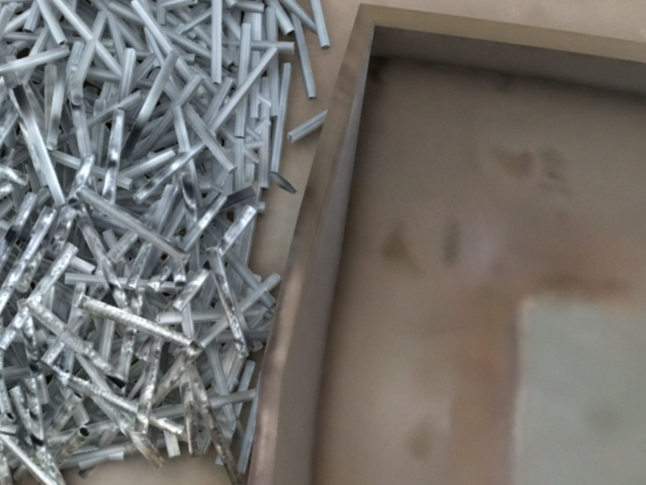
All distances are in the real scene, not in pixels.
Query: What's the distance between the spot at pixel 453,64 and the spot at pixel 411,302?
Result: ~7.2 centimetres
Query: What's the camera depth reading for the spot at pixel 453,64?
Result: ~34.8 centimetres
Query: How much is the distance from the spot at pixel 187,41 to the spot at pixel 94,18?
Result: ~3.3 centimetres
Query: Find the real distance, not the image one, between the spot at pixel 326,424 and the spot at pixel 496,229.
Result: ~7.2 centimetres
Query: Find the distance between the spot at pixel 21,382 and the camera.
Result: ~32.6 centimetres
Query: What's the distance to the spot at pixel 496,229 from the camera position?
Result: ~33.3 centimetres
